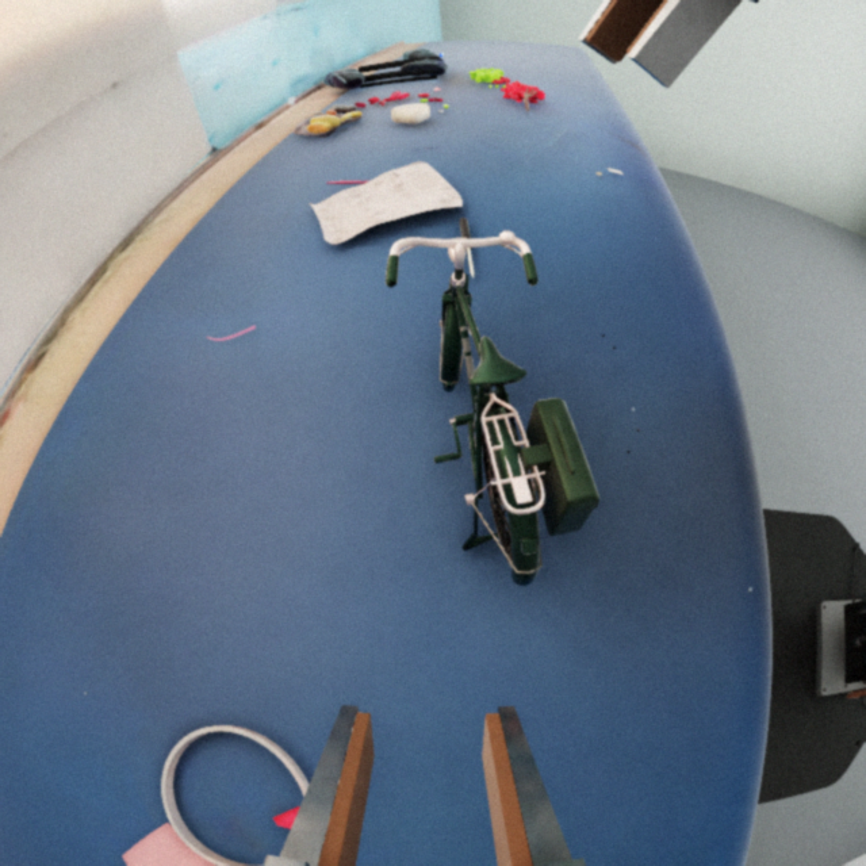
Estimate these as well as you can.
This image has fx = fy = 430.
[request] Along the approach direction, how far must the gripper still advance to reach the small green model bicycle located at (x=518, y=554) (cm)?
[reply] 6.2 cm
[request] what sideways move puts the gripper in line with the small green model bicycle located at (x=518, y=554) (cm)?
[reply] Right 3.1 cm
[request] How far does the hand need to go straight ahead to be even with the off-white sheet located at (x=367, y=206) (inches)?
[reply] 11.8 in
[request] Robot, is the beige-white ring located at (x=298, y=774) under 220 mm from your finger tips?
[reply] Yes
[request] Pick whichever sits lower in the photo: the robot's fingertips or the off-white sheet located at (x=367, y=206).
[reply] The robot's fingertips
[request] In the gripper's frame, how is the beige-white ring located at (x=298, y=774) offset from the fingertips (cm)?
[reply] Left 6.0 cm, down 8.6 cm, forward 6.0 cm
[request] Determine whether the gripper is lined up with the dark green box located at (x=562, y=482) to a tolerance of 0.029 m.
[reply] No
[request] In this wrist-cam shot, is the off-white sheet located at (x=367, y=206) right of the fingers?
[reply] No
